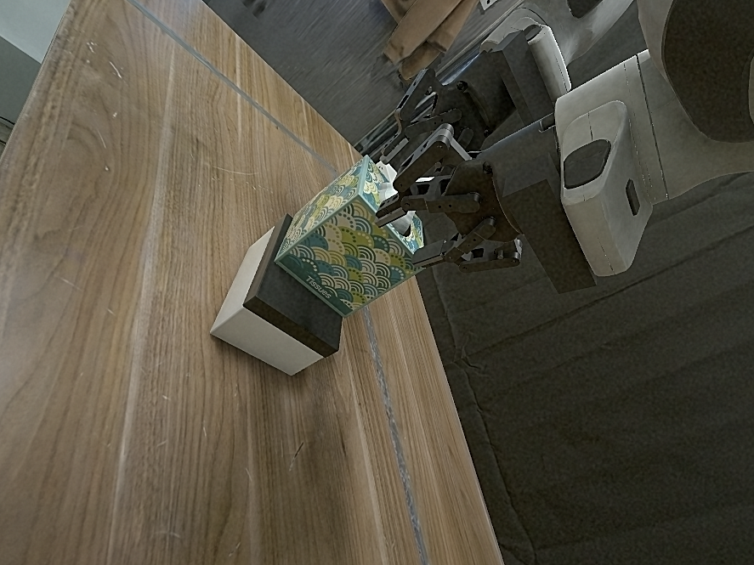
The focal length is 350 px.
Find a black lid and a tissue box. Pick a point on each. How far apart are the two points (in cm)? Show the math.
Black lid: pixel (323, 327), depth: about 41.1 cm
Tissue box: pixel (341, 218), depth: about 35.8 cm
Difference in the image plane: about 11.6 cm
Depth difference = 41.1 - 35.8 = 5.3 cm
Total distance = sqrt(difference in the image plane^2 + depth difference^2) = sqrt(11.6^2 + 5.3^2) = 12.8 cm
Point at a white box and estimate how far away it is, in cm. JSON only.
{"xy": [258, 334], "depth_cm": 38.6}
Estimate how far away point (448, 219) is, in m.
0.96
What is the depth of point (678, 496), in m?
0.56
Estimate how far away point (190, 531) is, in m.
0.29
